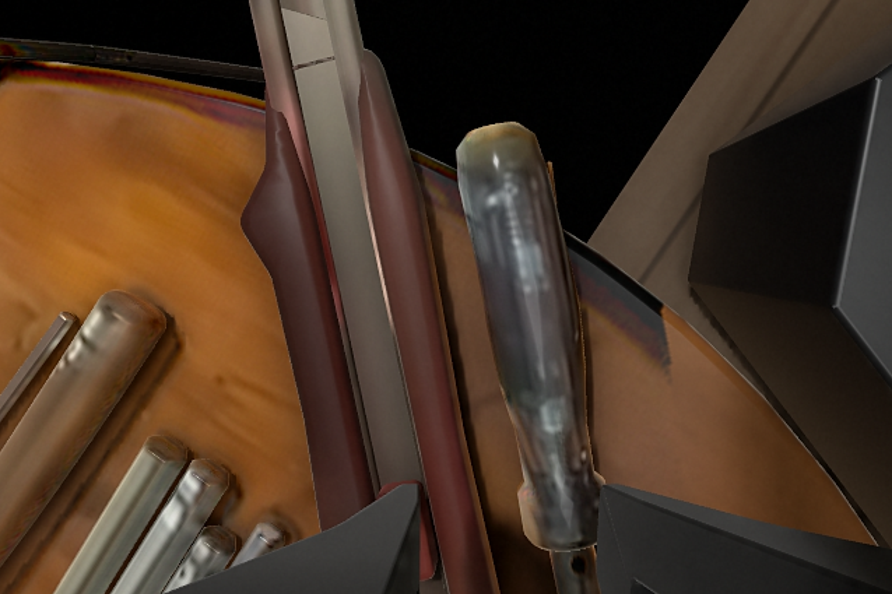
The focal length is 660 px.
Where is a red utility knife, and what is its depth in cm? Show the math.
Position in the image: (351, 362)
Endpoints: (289, 356), (444, 316)
Size in the image = sqrt((444 - 289)^2 + (356 - 316)^2) = 160 px
True size: about 3.2 cm
Depth = focal length * true size / size in the image = 660 * 3.2 / 160 = 13.2 cm
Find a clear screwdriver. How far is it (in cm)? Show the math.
Position in the image: (566, 494)
Endpoints: (508, 413), (585, 398)
Size in the image = sqrt((585 - 508)^2 + (413 - 398)^2) = 78 px
True size: about 1.5 cm
Depth = focal length * true size / size in the image = 660 * 1.5 / 78 = 12.7 cm
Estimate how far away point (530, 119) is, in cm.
50.0
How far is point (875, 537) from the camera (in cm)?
48.4
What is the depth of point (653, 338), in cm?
13.4
